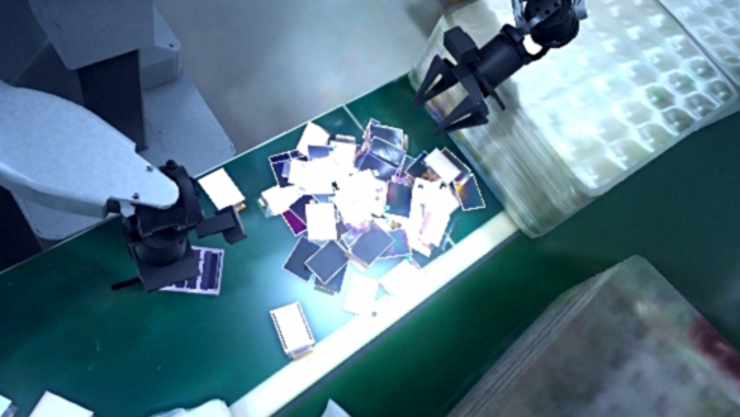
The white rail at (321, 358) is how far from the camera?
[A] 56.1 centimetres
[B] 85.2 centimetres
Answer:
B
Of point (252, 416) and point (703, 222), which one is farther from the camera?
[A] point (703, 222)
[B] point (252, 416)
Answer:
A
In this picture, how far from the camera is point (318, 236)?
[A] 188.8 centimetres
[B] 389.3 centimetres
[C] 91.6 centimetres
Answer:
C
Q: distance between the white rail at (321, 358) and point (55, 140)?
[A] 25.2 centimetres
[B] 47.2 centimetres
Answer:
B
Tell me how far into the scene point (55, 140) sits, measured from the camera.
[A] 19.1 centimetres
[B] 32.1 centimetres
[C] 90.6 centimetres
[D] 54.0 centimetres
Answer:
D
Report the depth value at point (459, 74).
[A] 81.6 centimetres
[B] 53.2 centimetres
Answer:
A
